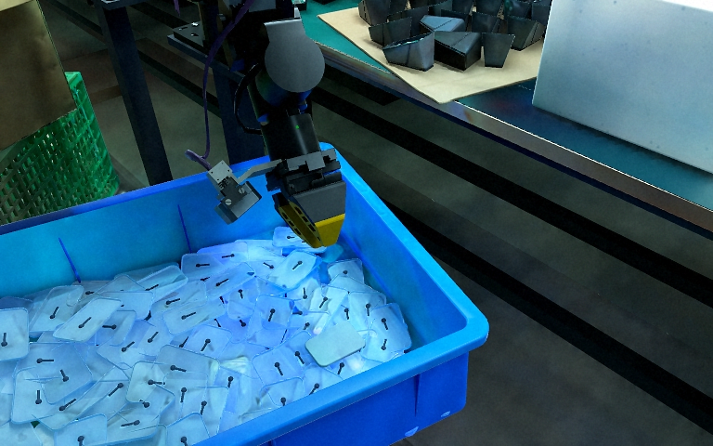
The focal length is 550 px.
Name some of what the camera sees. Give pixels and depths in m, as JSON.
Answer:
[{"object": "translucent rounded plate", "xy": [80, 321], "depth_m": 0.663}, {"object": "cardboard sheet", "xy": [448, 89], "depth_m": 0.688}, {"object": "small white cover", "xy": [330, 348], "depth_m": 0.663}]

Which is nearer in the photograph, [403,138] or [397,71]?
[397,71]

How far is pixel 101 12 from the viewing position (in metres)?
1.015

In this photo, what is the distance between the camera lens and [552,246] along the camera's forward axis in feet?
5.086

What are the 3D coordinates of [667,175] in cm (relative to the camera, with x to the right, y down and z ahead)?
(30.8, -4.7, 54.2)

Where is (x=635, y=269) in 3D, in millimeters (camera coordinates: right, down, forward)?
(752, 126, 1474)

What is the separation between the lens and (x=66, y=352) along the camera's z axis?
0.657 meters

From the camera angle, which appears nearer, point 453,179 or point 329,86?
point 453,179

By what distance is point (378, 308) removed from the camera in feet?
2.393

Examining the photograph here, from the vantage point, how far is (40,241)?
0.694 metres

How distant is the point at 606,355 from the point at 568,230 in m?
0.404

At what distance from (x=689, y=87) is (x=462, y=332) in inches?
12.48

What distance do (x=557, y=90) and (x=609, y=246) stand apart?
2.697 feet

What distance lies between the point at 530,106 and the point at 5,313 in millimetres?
690

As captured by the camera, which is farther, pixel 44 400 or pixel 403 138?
pixel 403 138

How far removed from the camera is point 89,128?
5.381 feet

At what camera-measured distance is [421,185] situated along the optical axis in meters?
1.789

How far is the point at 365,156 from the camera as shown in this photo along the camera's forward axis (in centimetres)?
192.8
